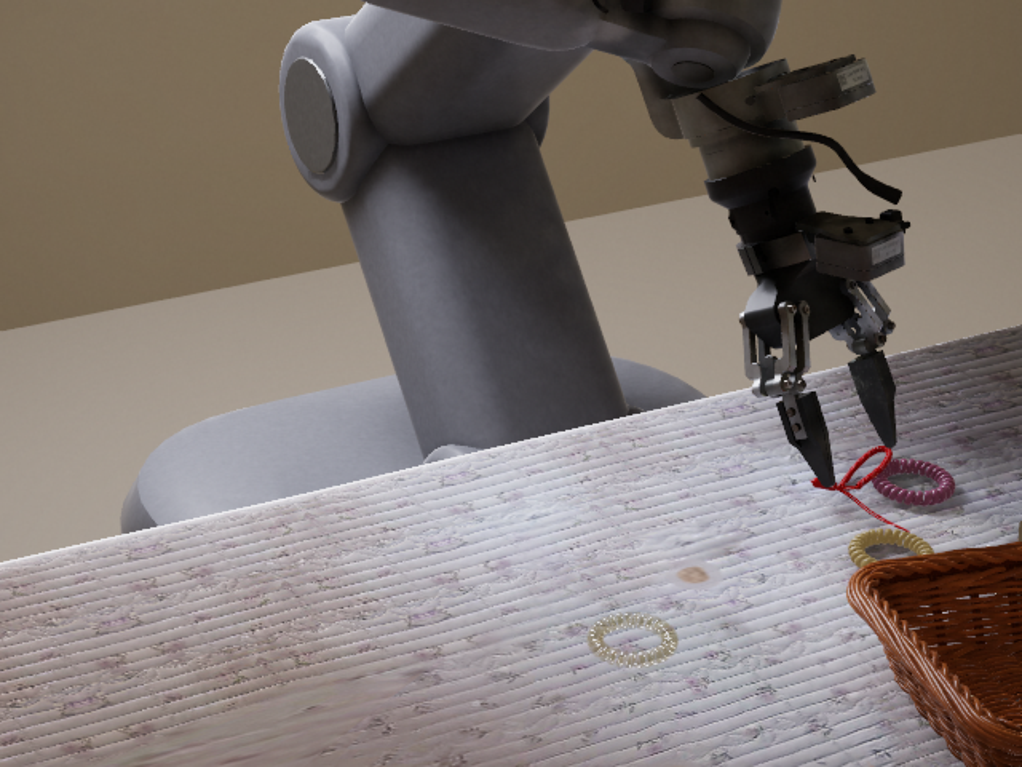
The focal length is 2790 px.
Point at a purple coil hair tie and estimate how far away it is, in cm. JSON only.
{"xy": [944, 491], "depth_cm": 182.1}
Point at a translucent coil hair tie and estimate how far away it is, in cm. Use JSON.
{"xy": [665, 647], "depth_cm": 163.6}
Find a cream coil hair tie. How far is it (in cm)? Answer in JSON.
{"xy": [917, 544], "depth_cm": 175.9}
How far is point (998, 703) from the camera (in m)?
1.590
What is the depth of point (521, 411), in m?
2.283
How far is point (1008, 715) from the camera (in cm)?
157.7
